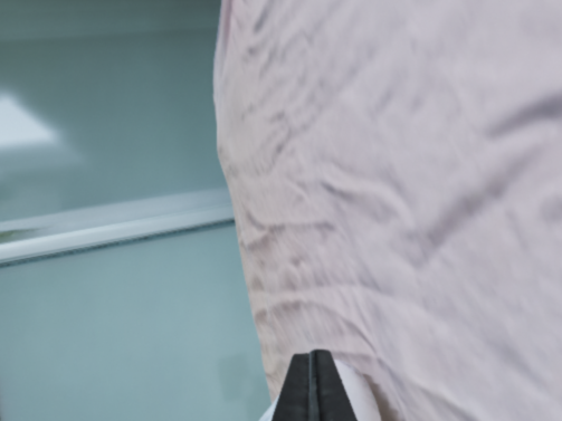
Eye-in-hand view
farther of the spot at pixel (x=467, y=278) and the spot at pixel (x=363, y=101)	The spot at pixel (x=363, y=101).
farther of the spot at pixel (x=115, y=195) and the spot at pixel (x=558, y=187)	The spot at pixel (x=115, y=195).
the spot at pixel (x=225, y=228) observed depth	885 millimetres.
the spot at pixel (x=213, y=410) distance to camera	817 millimetres.
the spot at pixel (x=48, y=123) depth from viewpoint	892 millimetres.
